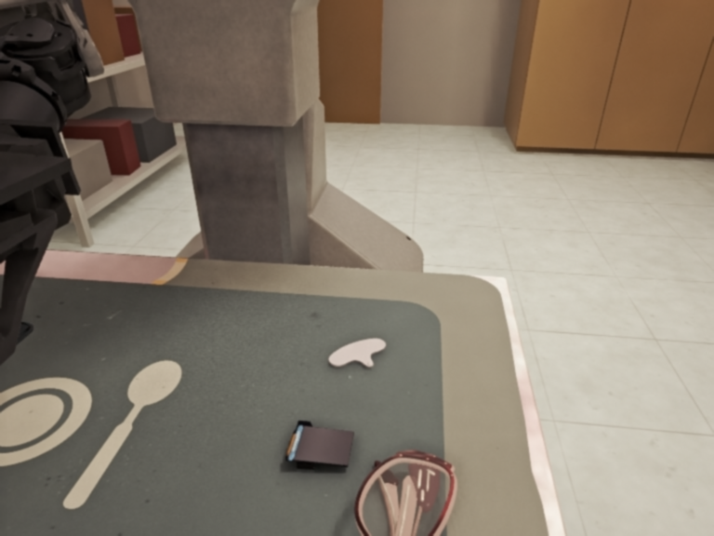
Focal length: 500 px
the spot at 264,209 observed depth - 62.9 cm.
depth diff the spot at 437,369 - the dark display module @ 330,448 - 6.2 cm.
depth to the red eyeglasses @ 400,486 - 23.6 cm.
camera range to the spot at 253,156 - 59.6 cm.
